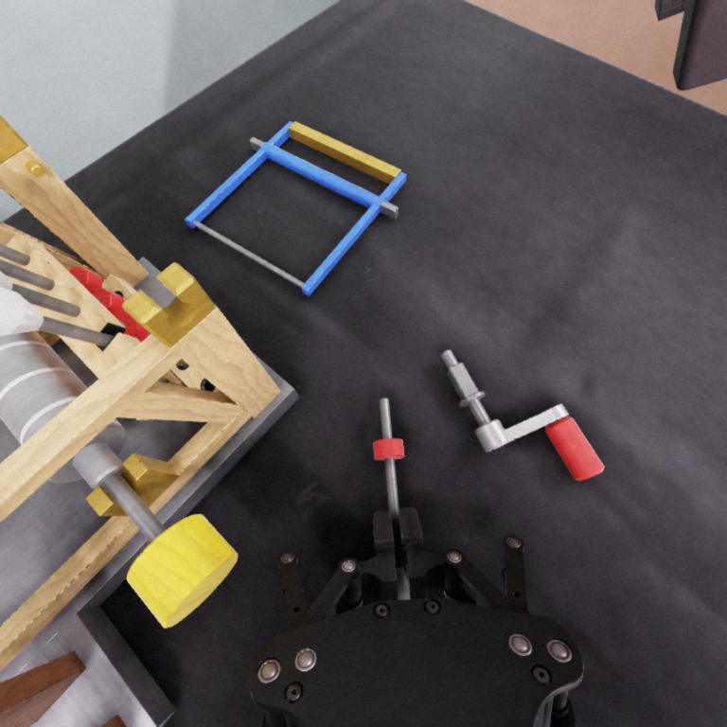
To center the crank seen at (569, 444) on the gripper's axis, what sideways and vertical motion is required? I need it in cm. Move the gripper 8.1 centimetres right and 3.1 centimetres up.
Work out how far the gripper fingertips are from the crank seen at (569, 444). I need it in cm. I estimate 8.8 centimetres.
